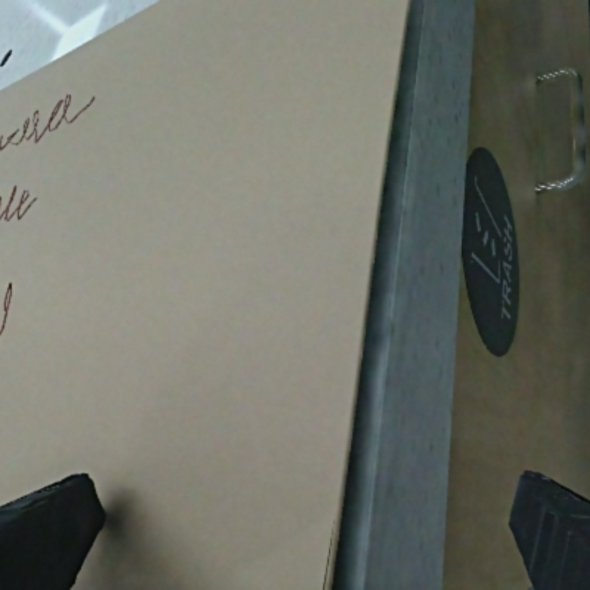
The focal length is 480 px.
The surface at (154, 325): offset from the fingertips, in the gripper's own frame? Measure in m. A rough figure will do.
Left 0.03 metres, up 0.02 metres, forward 0.02 metres.
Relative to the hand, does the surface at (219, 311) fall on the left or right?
Left.
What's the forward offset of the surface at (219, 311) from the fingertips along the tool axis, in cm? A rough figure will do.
2 centimetres.
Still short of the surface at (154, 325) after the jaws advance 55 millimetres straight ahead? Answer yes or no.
No.
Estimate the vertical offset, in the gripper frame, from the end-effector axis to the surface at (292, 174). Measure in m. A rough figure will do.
Up 0.05 metres.
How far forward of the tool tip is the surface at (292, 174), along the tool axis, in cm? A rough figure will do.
3 centimetres.
